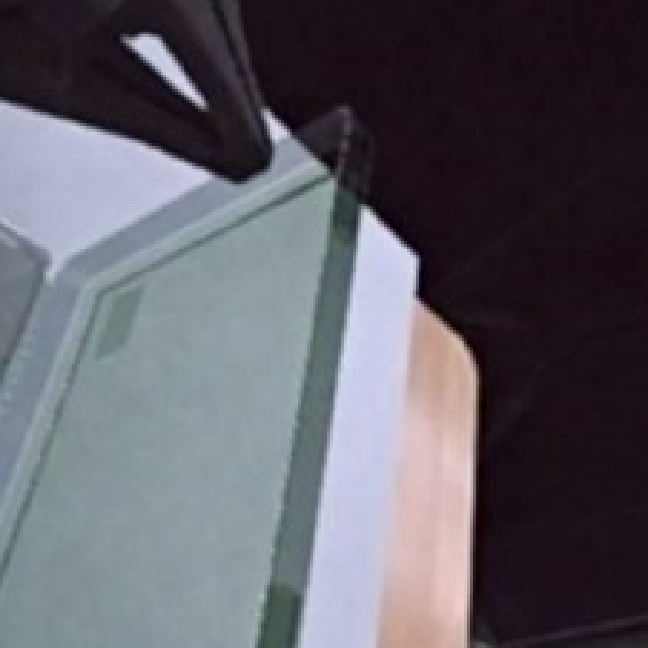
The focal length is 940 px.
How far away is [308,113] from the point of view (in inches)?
63.10

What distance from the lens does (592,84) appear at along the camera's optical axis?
58.26 inches

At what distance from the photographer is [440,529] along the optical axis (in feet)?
1.891

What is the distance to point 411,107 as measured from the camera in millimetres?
1547

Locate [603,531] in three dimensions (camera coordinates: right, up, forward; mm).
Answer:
(456, -339, 1509)

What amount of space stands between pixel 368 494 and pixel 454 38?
1.114 metres

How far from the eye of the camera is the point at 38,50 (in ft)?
0.802

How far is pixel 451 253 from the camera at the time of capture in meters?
1.686

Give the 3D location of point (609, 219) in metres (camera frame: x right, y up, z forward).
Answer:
(0.507, 0.185, 1.653)

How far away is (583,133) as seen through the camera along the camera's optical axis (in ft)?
4.963

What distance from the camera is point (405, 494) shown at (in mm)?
562

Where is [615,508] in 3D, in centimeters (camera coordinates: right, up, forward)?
(46.3, -29.4, 147.3)

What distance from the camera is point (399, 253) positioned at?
2.028 ft
